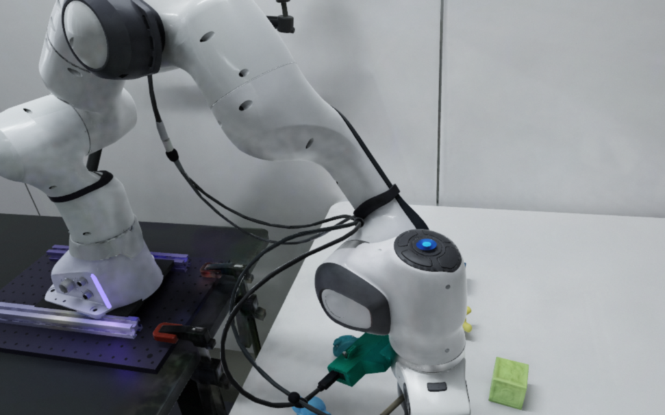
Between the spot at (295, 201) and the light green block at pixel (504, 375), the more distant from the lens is the spot at (295, 201).
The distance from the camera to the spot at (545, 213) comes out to 1.328 m.
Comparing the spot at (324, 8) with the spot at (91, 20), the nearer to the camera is the spot at (91, 20).
